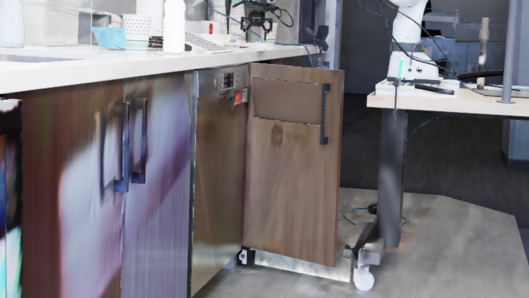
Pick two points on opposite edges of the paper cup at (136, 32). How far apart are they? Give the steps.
Real size: about 11.3 cm
Opposite edges: (135, 52), (137, 14)
Apparent size = sqrt((137 - 135)^2 + (52 - 14)^2) = 38 px
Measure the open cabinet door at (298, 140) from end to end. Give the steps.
Real size: about 82.6 cm
Opposite edges: (295, 272), (300, 66)
Apparent size = sqrt((300 - 295)^2 + (272 - 66)^2) = 206 px
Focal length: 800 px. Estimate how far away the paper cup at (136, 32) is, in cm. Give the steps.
Depth = focal length * real size / apparent size = 800 * 11.3 / 38 = 237.9 cm
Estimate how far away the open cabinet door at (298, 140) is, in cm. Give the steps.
Depth = focal length * real size / apparent size = 800 * 82.6 / 206 = 320.8 cm
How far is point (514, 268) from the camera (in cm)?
341.3
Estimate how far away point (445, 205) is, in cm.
458.4
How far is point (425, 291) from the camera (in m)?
3.046
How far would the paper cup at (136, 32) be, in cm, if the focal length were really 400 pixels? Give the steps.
Depth = focal length * real size / apparent size = 400 * 11.3 / 38 = 118.9 cm
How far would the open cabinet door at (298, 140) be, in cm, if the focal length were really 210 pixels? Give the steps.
Depth = focal length * real size / apparent size = 210 * 82.6 / 206 = 84.2 cm
